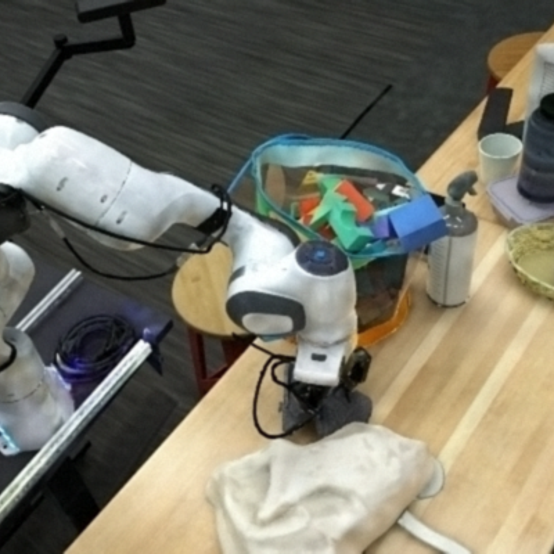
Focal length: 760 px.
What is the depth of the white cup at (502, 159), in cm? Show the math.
Real size ≈ 7.3 cm
Opposite edges: (480, 159), (517, 159)
Apparent size = 517 - 480 = 37 px
Distance = focal length * real size / apparent size = 760 * 7.3 / 37 = 149.9 cm
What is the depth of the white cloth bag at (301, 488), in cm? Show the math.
Real size ≈ 36.6 cm
Opposite edges: (206, 488), (442, 488)
Apparent size = 442 - 206 = 236 px
Distance = focal length * real size / apparent size = 760 * 36.6 / 236 = 117.9 cm
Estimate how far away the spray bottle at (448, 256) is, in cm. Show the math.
Real size ≈ 7.9 cm
Opposite edges: (428, 254), (473, 260)
Apparent size = sqrt((473 - 428)^2 + (260 - 254)^2) = 45 px
Distance = focal length * real size / apparent size = 760 * 7.9 / 45 = 133.4 cm
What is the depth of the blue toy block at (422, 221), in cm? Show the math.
Real size ≈ 7.4 cm
Opposite edges: (396, 233), (440, 213)
Apparent size = sqrt((440 - 396)^2 + (233 - 213)^2) = 48 px
Distance = focal length * real size / apparent size = 760 * 7.4 / 48 = 117.2 cm
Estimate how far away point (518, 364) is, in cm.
130.7
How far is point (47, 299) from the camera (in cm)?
164.2
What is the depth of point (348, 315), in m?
1.033
